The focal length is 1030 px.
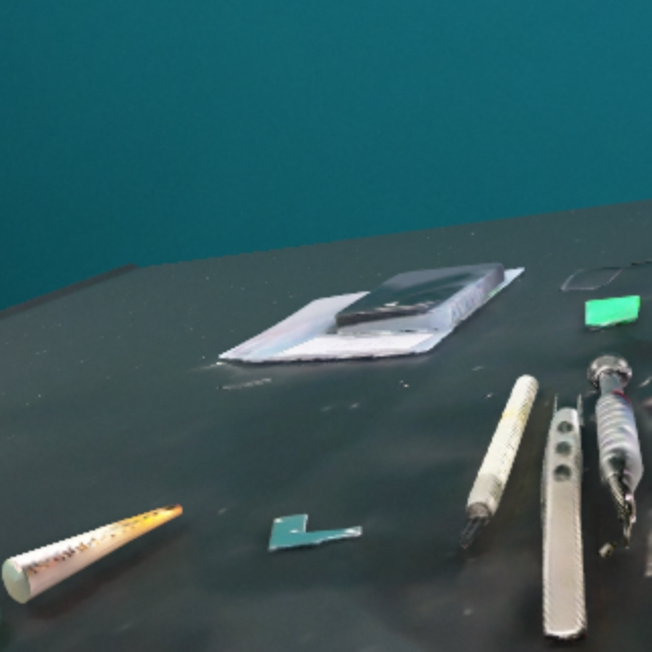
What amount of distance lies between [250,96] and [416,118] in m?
0.232

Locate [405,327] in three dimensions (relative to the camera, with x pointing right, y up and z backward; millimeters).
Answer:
(42, 0, -562)

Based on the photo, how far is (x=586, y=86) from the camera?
3.788 ft

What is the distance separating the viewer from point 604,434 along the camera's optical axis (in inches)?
13.38

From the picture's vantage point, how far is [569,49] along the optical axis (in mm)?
1152

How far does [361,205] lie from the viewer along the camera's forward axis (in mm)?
1316

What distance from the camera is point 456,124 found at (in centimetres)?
123.1

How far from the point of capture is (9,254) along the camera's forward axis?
162.5 centimetres

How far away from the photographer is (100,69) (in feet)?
4.734

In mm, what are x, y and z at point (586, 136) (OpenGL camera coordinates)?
(281, 208, -1170)

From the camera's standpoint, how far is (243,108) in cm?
135.4

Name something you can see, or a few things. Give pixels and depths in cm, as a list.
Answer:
- ribbed silver screwdriver [618,438]: 33.1 cm
- off-white scalpel [489,495]: 31.3 cm
